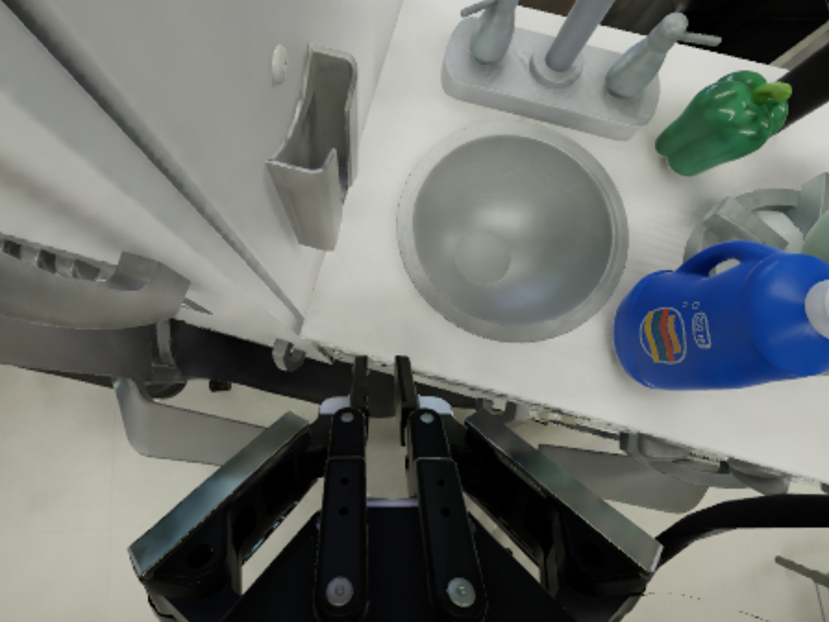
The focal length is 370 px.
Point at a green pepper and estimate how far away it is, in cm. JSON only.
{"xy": [720, 134], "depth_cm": 22.7}
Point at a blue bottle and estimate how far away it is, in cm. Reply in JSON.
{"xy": [702, 330], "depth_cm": 18.3}
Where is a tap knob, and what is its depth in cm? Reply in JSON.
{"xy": [635, 76], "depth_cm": 24.4}
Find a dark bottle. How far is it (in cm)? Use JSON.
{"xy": [826, 73], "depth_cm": 22.7}
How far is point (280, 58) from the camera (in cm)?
10.5
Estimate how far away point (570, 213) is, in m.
0.30
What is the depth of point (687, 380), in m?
0.20
